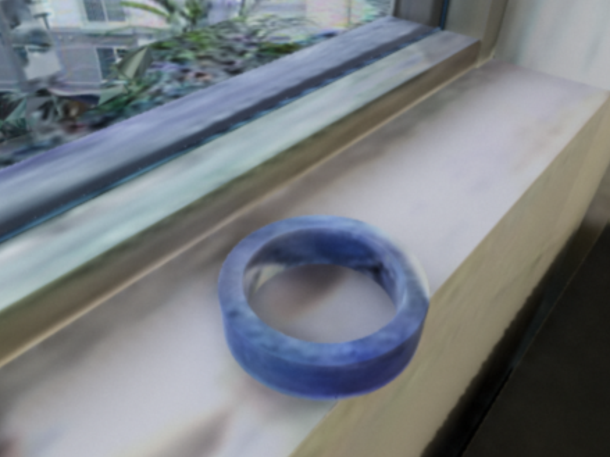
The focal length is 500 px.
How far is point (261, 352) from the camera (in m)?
0.212
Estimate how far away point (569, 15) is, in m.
0.483
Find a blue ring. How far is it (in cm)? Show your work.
Location: (275, 349)
Endpoints: (219, 308), (429, 308)
Size in the image = 429 - 219 = 210 px
Physical size: about 9.6 cm
Distance from the camera = focal length * physical size / size in the image = 500 * 9.6 / 210 = 22.9 cm
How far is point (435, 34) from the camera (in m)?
0.513
